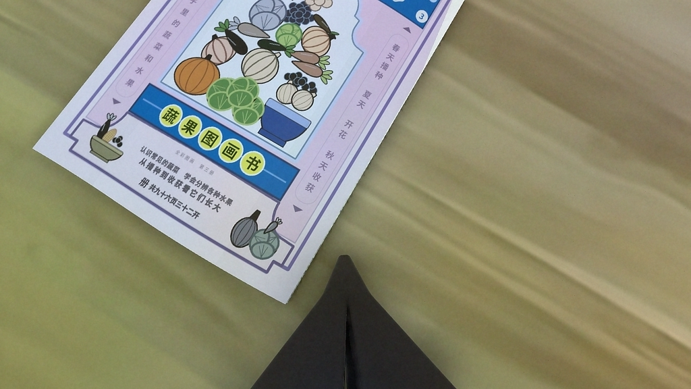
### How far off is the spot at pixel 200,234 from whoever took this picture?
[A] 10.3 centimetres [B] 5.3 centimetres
[A] 10.3 centimetres

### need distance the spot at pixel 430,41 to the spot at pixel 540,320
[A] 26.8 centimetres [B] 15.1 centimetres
[B] 15.1 centimetres

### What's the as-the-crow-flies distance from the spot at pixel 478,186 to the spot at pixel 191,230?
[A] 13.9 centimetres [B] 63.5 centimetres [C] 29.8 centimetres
[A] 13.9 centimetres

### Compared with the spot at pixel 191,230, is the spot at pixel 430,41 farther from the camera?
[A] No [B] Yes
[B] Yes

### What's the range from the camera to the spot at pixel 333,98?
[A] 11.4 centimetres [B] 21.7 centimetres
[A] 11.4 centimetres

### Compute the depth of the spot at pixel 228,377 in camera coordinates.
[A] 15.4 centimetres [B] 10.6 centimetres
[B] 10.6 centimetres

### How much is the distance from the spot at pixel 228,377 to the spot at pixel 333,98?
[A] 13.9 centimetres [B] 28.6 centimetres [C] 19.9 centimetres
[A] 13.9 centimetres

